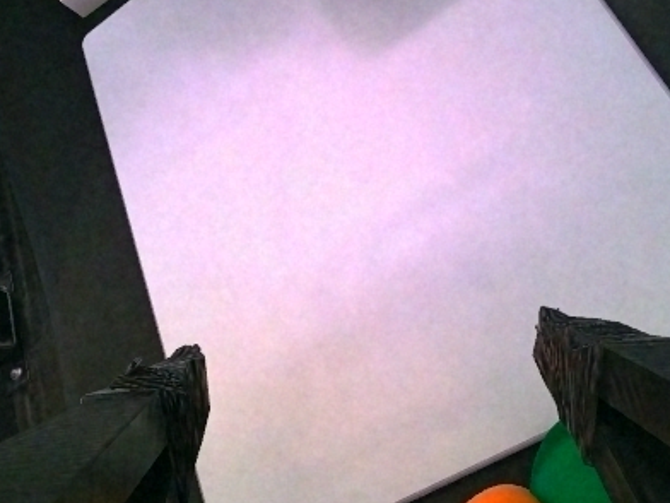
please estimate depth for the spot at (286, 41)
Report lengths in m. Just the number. 0.425
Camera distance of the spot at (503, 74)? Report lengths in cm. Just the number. 35.4
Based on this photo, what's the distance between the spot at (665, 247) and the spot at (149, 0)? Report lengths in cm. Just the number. 35.5
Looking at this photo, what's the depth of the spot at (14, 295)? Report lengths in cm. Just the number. 48.8
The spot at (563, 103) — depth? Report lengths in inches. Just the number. 13.2
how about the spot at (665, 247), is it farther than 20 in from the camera Nope
